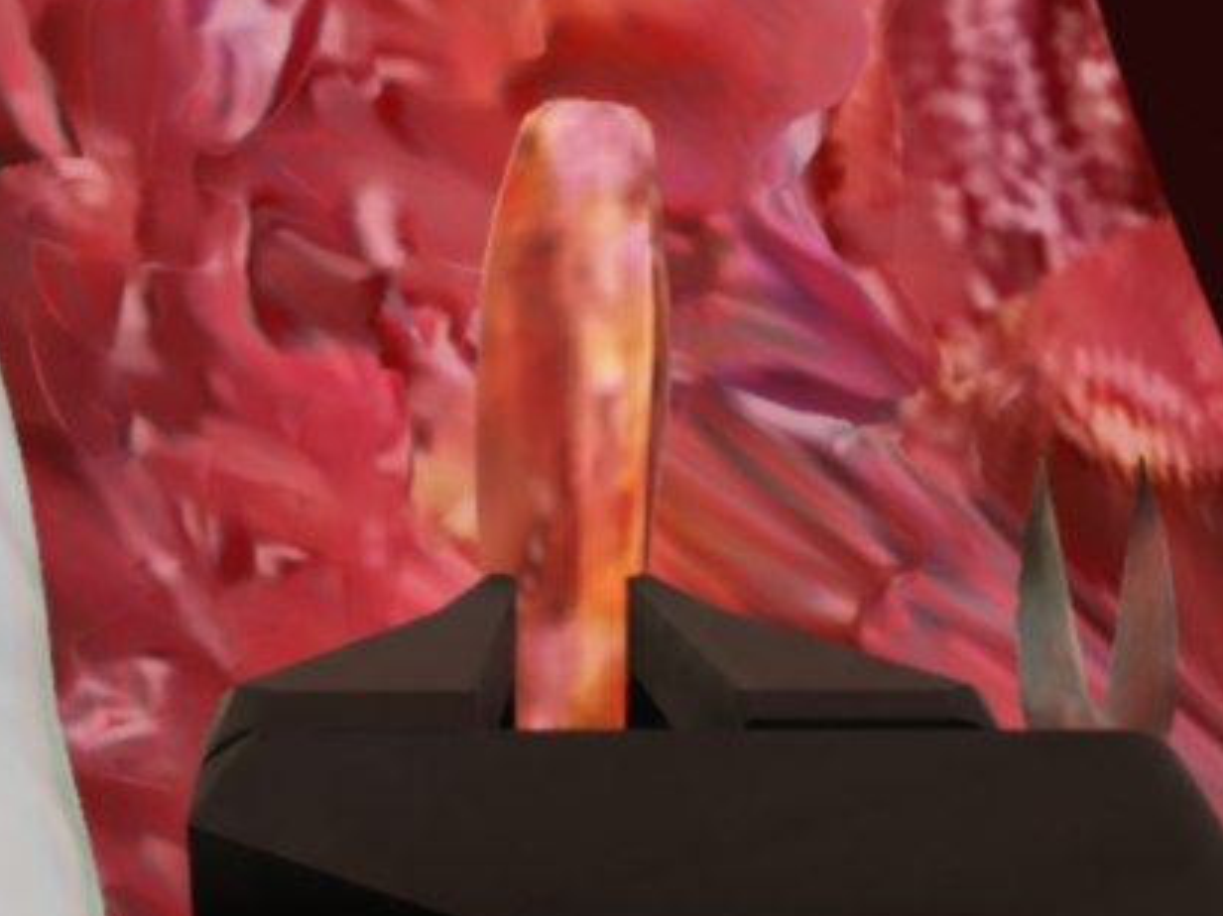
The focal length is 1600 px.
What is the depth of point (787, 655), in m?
0.132
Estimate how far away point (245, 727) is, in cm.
11.3
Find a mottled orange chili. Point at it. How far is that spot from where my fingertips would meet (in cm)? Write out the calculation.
Where the fingertips would meet: at (567, 620), depth ≈ 19.4 cm
Mottled orange chili: at (543, 307), depth ≈ 17.8 cm
Ahead = object depth − fingertip depth = 17.8 − 19.4 = -1.6 cm
Right of the fingertips ≈ -0.3 cm
Down from the fingertips ≈ -3.6 cm
Distance = √(ahead² + right² + down²) = √((-1.6)² + (-0.3)² + (-3.6)²) = 4.0 cm
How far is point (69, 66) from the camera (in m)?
0.318
